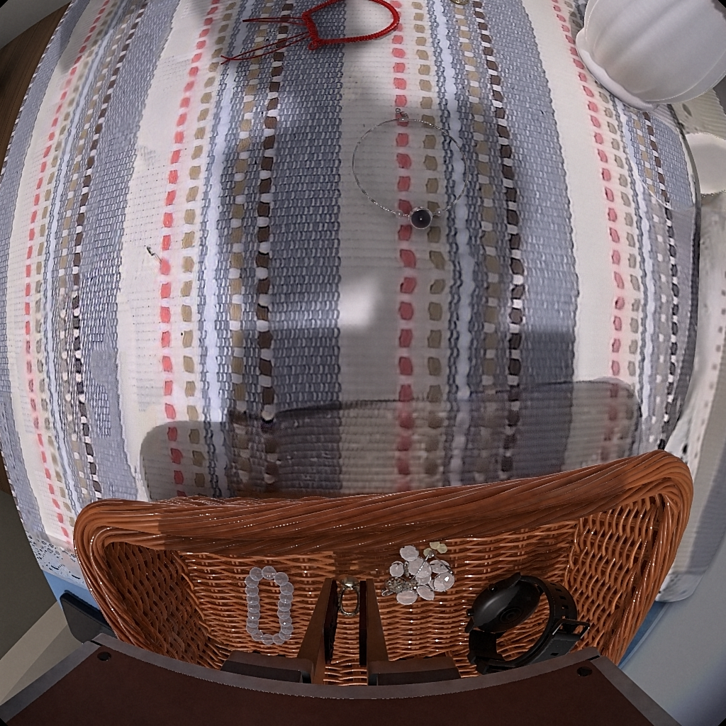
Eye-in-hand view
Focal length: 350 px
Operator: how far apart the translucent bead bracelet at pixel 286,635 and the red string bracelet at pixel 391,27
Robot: 14.7 inches
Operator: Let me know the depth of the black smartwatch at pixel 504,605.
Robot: 6.2 inches
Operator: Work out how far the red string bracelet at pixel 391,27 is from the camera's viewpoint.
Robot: 5.5 inches
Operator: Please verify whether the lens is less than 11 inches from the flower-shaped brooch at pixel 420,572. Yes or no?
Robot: yes
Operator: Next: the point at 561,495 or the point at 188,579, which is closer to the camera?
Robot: the point at 561,495
